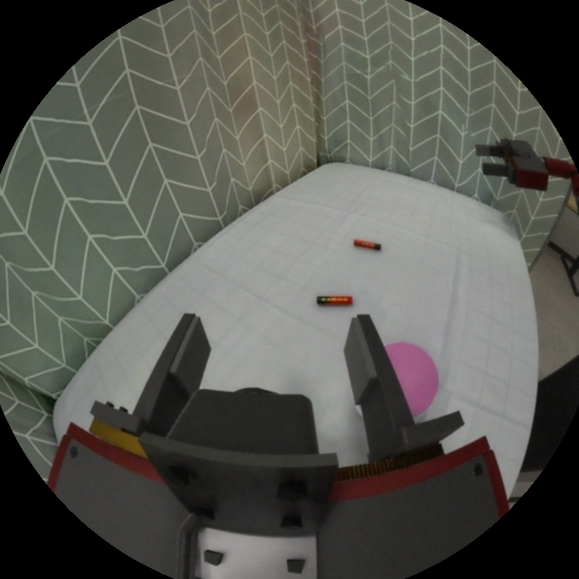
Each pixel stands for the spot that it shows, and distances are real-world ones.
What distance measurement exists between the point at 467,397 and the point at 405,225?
30.6cm

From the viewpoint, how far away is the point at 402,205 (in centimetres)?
39.3

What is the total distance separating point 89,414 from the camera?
18.1 cm

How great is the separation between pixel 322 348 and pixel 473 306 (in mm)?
220

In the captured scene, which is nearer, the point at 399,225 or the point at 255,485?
the point at 255,485

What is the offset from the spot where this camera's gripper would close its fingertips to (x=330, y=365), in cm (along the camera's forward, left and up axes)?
(9.8, -5.0, -5.4)

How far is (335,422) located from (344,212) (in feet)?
1.183

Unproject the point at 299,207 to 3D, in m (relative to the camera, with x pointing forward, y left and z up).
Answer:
(0.426, -0.021, 0.171)

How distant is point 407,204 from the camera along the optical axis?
39.4 centimetres

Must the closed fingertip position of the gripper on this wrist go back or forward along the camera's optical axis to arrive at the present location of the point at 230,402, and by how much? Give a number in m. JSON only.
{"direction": "back", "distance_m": 0.079}

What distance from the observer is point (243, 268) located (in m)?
0.326

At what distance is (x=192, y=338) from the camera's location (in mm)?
94

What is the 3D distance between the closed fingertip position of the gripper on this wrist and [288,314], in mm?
147

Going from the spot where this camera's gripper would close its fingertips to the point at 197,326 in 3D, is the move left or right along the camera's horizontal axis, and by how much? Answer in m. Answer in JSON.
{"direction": "left", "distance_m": 0.039}

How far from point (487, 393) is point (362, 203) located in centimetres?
40.5

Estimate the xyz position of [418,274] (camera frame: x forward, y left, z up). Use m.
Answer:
(0.269, -0.184, 0.022)

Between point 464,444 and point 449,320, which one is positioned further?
point 449,320

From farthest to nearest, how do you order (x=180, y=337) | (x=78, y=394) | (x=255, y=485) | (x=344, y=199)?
(x=344, y=199)
(x=78, y=394)
(x=180, y=337)
(x=255, y=485)

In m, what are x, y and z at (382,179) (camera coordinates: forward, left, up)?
(0.494, -0.254, 0.301)

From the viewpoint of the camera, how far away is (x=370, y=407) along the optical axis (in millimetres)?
77

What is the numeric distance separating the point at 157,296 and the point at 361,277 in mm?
323

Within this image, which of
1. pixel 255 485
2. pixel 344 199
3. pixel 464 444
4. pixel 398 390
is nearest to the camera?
pixel 255 485

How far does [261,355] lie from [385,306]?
0.159 meters

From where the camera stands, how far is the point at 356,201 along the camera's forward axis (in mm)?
418

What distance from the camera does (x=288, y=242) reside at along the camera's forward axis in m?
0.352

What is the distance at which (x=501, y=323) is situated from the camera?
0.190m

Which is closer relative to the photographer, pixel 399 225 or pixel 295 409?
pixel 295 409
